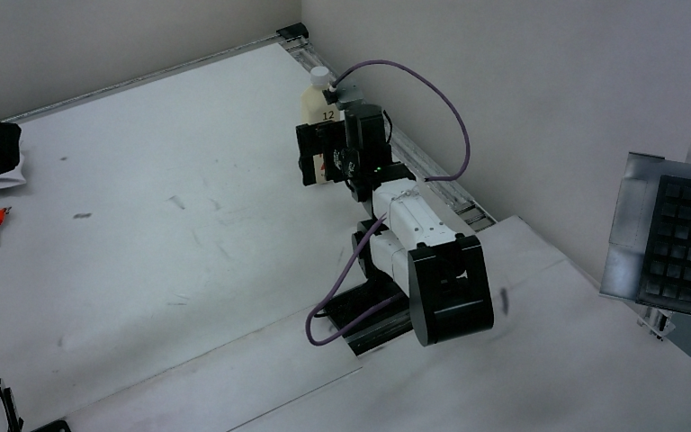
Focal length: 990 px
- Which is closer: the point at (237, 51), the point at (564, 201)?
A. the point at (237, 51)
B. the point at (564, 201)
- B
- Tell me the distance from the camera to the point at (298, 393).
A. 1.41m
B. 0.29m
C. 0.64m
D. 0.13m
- A
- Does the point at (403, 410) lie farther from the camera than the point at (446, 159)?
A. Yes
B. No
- B
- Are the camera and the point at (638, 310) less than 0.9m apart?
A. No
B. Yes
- A
